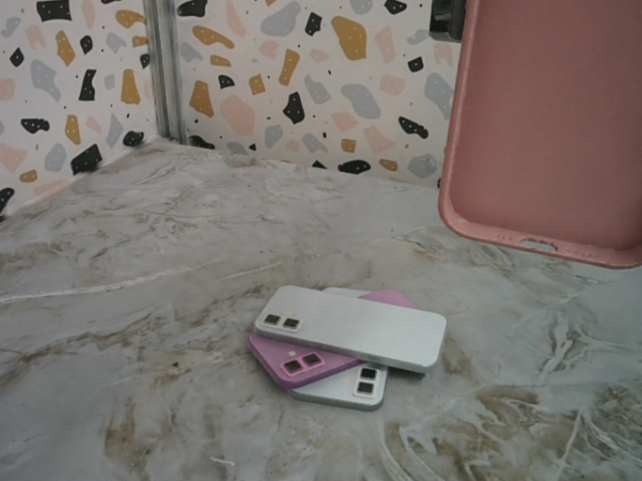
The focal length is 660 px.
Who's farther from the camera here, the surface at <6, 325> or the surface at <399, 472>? The surface at <6, 325>.
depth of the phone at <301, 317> 534 mm.
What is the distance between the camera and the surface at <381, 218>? 742 mm.
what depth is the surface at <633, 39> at 199 mm.
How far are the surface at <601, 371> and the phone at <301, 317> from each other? 235 mm.
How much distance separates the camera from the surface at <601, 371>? 519 mm.
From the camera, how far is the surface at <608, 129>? 216 mm.
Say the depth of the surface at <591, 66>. 207 mm.
